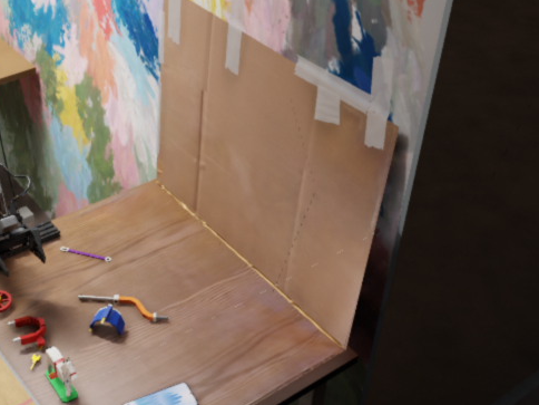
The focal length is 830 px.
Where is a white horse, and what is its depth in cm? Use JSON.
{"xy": [61, 377], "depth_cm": 178.1}
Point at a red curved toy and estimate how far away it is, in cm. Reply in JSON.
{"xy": [40, 324], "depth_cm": 196.4}
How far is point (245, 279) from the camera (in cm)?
213.9
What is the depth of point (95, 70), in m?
2.672
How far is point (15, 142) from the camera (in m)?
3.581
